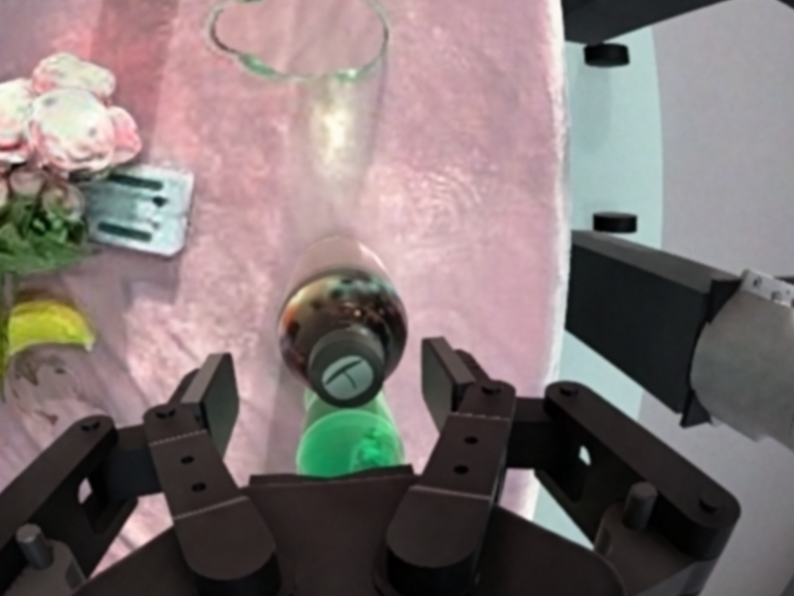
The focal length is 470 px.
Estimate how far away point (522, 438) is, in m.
0.10
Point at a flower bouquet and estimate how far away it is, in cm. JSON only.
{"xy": [0, 130], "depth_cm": 23.5}
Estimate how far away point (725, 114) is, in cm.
100.2
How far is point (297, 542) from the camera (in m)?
0.07
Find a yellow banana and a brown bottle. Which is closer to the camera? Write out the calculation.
Yellow banana: at (49, 323), depth ≈ 32.9 cm
Brown bottle: at (343, 289), depth ≈ 20.0 cm
Depths: 20.0 < 32.9
Closer to the camera: brown bottle
